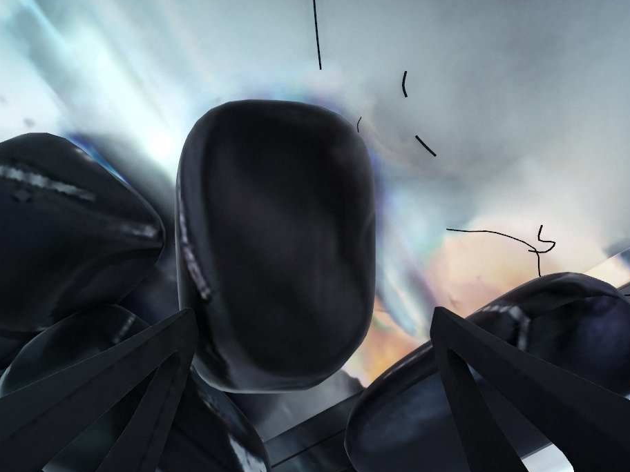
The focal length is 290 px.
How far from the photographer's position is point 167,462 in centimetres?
12.0

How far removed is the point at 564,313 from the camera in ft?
0.372

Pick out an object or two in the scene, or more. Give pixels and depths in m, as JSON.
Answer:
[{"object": "black case", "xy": [271, 330], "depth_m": 0.117}]

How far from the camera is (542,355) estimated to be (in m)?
0.117

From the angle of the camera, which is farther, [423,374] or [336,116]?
[423,374]

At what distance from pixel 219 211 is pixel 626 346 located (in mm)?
172

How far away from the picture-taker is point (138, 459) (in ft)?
0.276

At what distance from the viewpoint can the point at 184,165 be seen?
0.101 m

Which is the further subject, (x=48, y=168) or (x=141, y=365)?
(x=48, y=168)

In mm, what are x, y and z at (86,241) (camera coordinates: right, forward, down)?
(-84, 115, 1)

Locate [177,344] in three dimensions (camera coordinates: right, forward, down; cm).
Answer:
(-4.4, 9.9, 3.4)

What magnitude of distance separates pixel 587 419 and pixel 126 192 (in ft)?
0.520

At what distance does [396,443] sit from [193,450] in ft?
0.300

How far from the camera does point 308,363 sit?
0.126m

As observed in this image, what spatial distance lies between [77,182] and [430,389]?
16.8 cm

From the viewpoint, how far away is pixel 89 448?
0.108 m

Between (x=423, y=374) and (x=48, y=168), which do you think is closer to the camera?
(x=48, y=168)

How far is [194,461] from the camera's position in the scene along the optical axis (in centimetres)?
12.6
